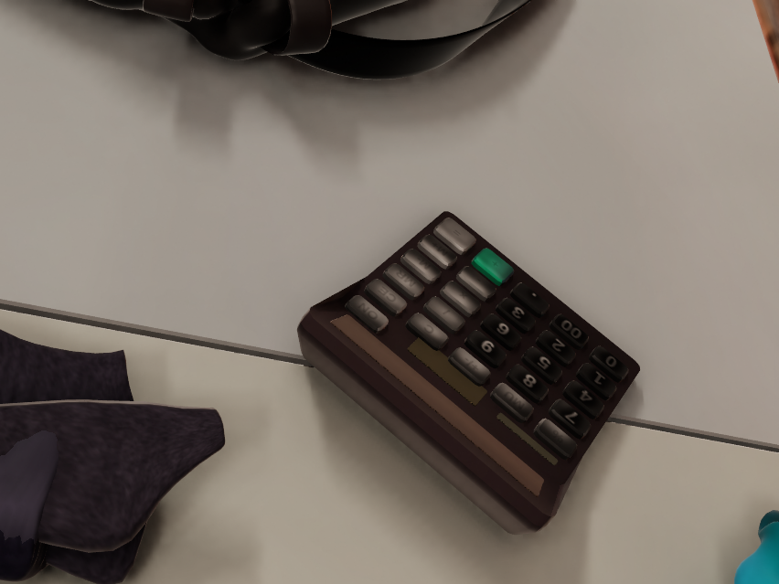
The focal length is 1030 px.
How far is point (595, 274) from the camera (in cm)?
51.3
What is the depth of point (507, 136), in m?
0.549
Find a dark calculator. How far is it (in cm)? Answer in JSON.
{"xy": [445, 351], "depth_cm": 42.8}
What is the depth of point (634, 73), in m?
0.613
